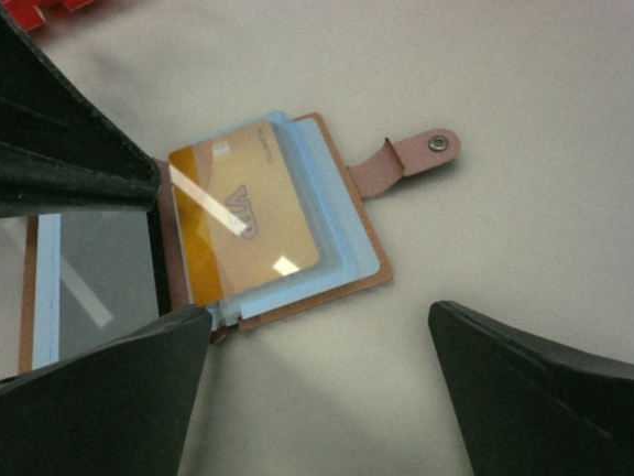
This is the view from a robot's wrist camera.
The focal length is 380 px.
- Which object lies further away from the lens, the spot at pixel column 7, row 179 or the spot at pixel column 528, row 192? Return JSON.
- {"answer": "spot at pixel column 528, row 192"}
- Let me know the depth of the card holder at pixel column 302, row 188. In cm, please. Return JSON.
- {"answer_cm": 16.8}
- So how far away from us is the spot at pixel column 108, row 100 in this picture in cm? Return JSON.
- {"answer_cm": 23.8}
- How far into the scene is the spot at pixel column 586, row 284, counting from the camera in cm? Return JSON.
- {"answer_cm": 15.5}
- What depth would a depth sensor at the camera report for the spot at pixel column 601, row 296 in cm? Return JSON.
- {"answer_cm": 15.2}
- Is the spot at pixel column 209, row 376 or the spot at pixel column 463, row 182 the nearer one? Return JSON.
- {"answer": "spot at pixel column 209, row 376"}
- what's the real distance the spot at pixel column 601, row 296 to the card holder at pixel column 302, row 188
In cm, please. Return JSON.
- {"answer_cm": 13.0}
